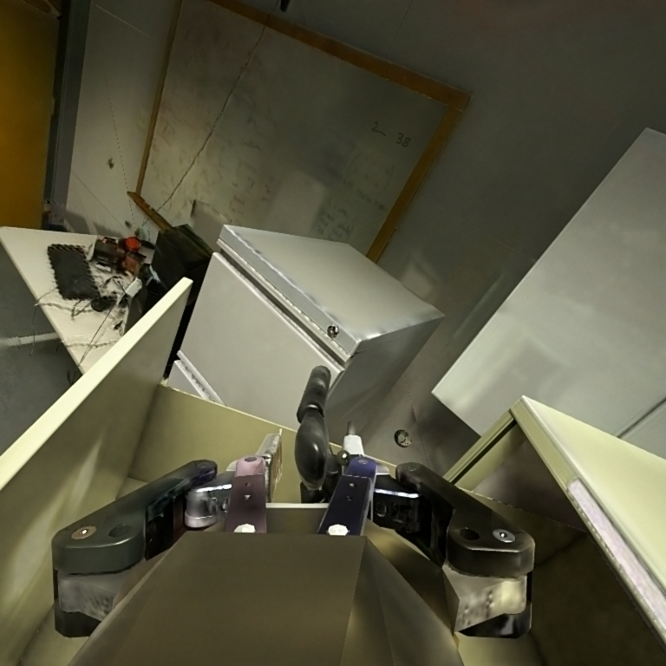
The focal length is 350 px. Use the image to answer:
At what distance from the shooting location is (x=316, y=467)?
0.532ft

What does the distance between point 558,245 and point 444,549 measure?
0.88m

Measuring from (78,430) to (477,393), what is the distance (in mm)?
935

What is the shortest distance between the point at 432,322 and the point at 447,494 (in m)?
0.77

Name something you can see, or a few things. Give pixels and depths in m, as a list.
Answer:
- keyboard [83, 281]: 1.684 m

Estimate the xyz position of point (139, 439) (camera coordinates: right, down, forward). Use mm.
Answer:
(-231, 126, 412)

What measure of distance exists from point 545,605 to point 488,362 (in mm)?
525

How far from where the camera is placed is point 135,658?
41 millimetres

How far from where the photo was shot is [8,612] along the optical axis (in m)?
0.21

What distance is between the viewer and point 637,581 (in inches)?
10.29

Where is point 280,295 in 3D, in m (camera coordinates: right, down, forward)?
(-0.096, -0.069, 0.634)

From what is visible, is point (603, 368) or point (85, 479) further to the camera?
point (603, 368)

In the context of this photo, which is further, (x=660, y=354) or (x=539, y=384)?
(x=539, y=384)

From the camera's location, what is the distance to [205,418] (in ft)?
1.32

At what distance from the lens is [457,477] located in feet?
1.58

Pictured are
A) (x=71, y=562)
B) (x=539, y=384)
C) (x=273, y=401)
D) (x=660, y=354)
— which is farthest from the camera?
(x=539, y=384)

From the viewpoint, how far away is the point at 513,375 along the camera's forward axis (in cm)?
89.3

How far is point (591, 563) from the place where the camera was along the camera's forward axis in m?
0.50
